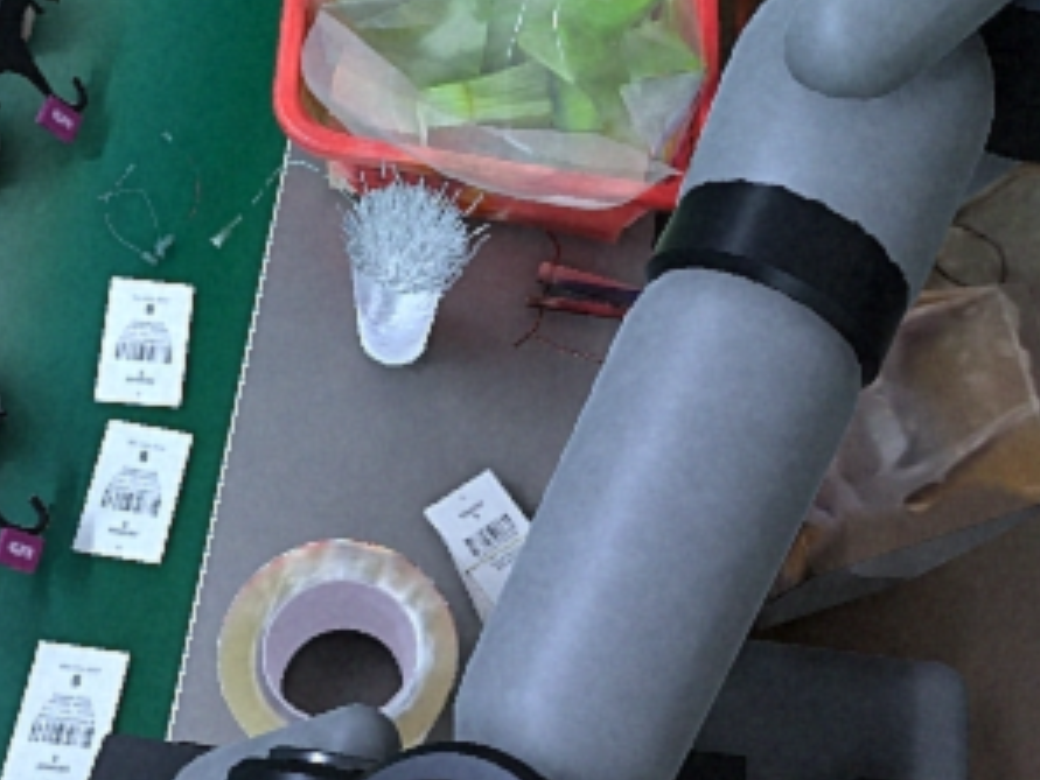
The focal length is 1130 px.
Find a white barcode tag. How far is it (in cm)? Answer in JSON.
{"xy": [127, 526], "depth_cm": 64.5}
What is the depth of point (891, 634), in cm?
154.7
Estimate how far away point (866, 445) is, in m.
1.14
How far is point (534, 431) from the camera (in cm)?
70.9
